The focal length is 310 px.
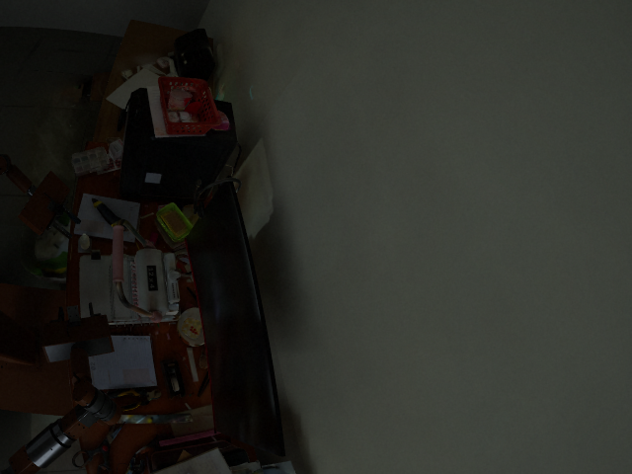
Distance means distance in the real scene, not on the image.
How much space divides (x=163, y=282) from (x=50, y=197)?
416 millimetres

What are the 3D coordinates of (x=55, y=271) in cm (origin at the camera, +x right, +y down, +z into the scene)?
(-100.2, 13.1, 89.7)

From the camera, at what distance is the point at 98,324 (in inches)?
21.09

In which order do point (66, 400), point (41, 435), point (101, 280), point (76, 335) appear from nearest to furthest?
point (41, 435) → point (76, 335) → point (101, 280) → point (66, 400)

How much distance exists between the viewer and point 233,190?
0.692 meters

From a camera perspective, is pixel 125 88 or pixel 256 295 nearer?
pixel 256 295

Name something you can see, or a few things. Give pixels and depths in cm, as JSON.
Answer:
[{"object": "black curved monitor", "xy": [213, 255], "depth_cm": 77.7}, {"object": "clear compartment box", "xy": [96, 163], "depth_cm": 88.4}, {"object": "red basket", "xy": [203, 86], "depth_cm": 80.5}, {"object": "black tape dispenser", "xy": [172, 366], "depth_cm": 76.5}]

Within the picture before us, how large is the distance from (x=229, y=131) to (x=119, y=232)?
435 millimetres

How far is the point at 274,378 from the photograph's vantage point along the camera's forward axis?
0.540 m

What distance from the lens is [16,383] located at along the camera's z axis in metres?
0.755

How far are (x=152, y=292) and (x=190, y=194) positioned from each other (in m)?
0.404

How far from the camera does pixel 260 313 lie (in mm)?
593

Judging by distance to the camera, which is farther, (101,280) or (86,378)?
(101,280)

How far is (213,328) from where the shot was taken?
77.7cm

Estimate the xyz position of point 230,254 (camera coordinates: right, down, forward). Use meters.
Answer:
(-0.198, 0.040, 0.701)

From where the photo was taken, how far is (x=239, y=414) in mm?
617

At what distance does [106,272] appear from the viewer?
0.777 metres

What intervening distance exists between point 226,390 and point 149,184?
0.673 meters
